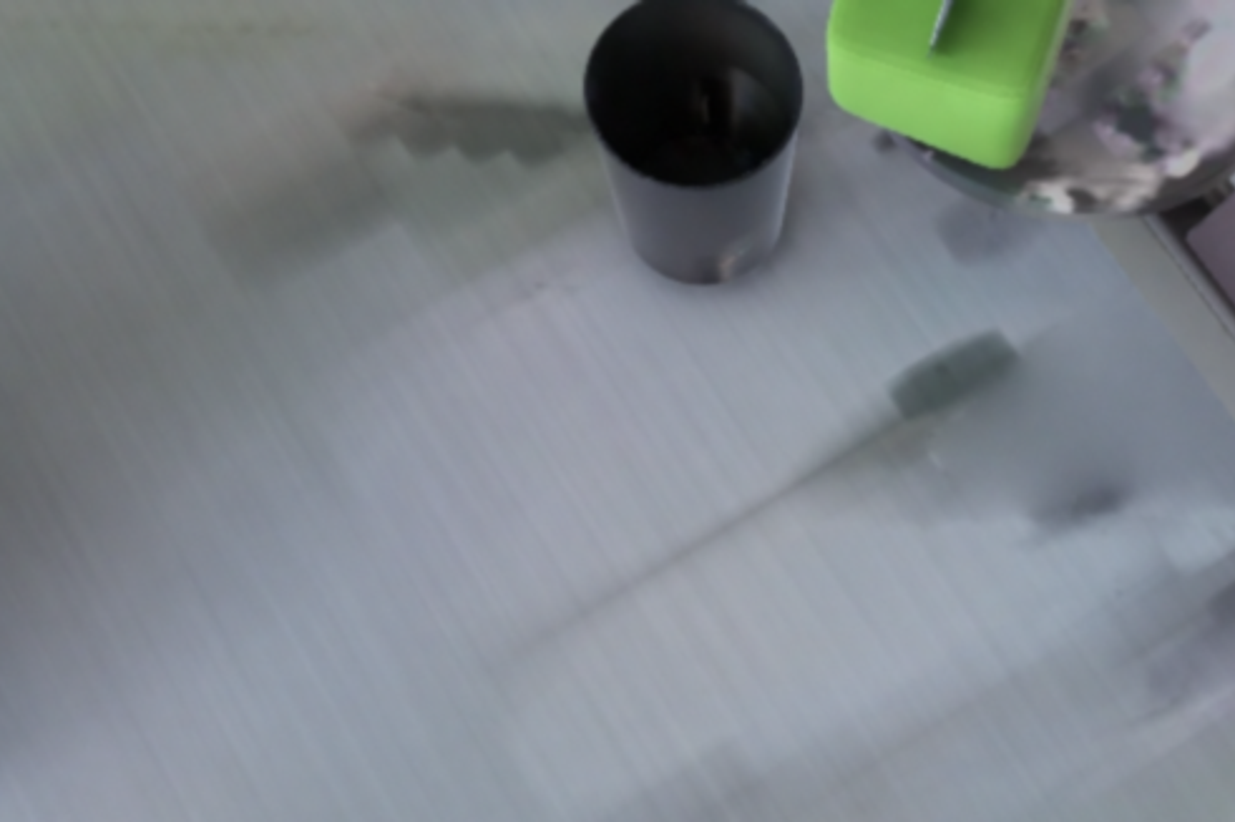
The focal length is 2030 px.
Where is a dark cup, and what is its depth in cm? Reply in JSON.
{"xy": [695, 172], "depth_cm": 90.6}
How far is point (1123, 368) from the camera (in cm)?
88.1
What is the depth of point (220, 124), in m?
0.927
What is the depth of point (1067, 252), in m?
0.898
